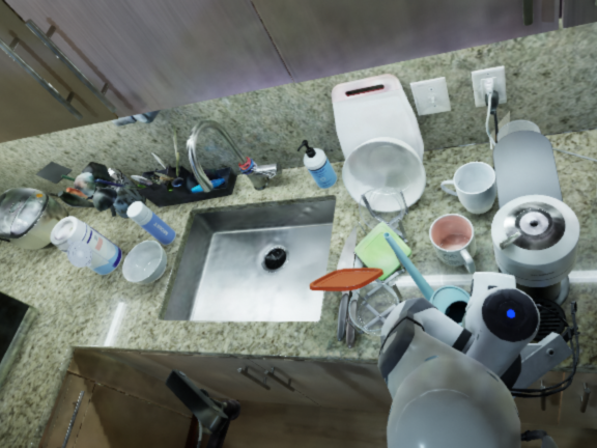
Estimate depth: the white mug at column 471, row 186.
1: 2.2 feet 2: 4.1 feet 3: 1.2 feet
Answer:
2
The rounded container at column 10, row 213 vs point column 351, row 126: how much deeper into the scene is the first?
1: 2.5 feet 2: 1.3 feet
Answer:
2
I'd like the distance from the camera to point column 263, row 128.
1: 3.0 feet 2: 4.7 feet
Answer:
2
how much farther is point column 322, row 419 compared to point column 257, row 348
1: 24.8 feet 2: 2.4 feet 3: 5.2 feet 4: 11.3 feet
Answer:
2
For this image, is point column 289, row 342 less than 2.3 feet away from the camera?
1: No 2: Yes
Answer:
1
